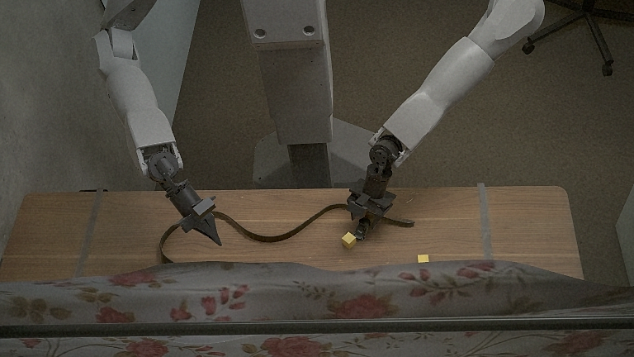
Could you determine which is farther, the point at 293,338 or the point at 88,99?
the point at 88,99

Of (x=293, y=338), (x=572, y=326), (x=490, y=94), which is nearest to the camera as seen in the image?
(x=572, y=326)

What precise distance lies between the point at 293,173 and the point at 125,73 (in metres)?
0.752

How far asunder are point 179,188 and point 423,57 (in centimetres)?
211.5

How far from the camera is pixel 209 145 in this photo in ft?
10.550

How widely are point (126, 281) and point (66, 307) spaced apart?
104 millimetres

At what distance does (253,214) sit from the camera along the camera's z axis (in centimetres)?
190.4

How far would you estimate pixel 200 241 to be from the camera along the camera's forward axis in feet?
6.125

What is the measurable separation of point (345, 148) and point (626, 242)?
110.0 cm

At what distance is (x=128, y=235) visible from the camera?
1898mm

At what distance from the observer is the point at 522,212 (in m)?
1.834

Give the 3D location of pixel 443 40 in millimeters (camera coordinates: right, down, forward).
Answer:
(617, -673, 3491)

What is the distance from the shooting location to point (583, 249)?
2734 millimetres

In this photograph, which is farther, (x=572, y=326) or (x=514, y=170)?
(x=514, y=170)

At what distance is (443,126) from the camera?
3163mm

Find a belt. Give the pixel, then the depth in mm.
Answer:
(298,228), 1842 mm

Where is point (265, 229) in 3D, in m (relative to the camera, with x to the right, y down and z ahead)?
(-0.135, 0.133, 1.872)

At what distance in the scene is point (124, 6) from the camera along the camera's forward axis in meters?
1.745
